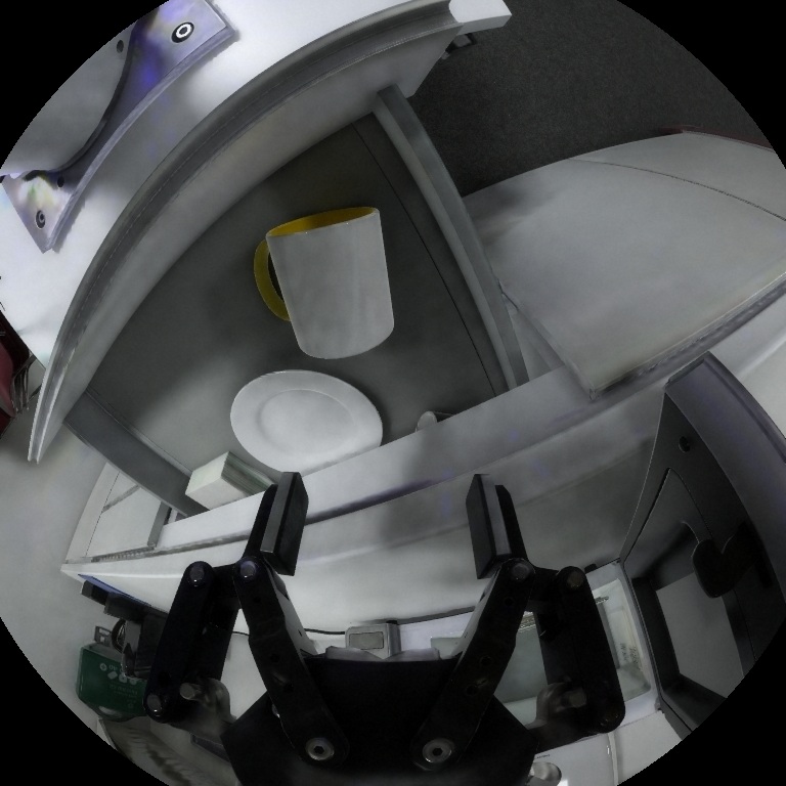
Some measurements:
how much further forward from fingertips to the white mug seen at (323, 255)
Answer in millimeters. 106 mm or so.
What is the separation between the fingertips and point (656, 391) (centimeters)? Close to 17.3 cm.
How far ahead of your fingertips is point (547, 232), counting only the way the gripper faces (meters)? Around 0.333 m forward.
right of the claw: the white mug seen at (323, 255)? No.
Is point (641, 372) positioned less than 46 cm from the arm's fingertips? Yes.
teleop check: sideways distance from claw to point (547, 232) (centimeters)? Looks like 21.5 cm right.
